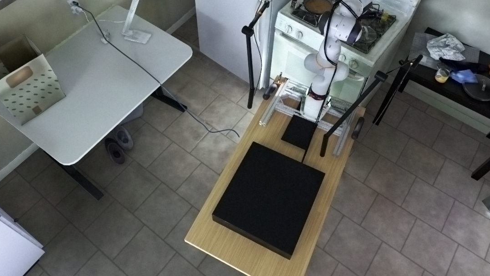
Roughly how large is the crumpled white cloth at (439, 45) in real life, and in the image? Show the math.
Physical span ≈ 27.2 cm
Edge pixels: (426, 45), (464, 47)
Span in the image = √((464 - 426)² + (47 - 45)²) = 38 px
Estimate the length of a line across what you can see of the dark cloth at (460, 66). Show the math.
Physical span ≈ 30.9 cm
Edge pixels: (445, 64), (488, 70)
Span in the image = √((488 - 445)² + (70 - 64)²) = 43 px
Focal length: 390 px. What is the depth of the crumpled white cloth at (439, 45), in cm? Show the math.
Depth = focal length × physical span / span in the image = 390 × 27.2 / 38 = 279.2 cm
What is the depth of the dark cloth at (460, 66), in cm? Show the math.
Depth = focal length × physical span / span in the image = 390 × 30.9 / 43 = 280.3 cm
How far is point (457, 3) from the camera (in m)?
2.690
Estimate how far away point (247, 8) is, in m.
2.782
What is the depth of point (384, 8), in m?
2.789
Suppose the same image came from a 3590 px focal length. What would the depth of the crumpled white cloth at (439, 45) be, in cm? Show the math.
Depth = focal length × physical span / span in the image = 3590 × 27.2 / 38 = 2569.7 cm
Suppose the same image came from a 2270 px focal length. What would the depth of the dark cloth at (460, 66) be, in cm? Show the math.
Depth = focal length × physical span / span in the image = 2270 × 30.9 / 43 = 1631.2 cm
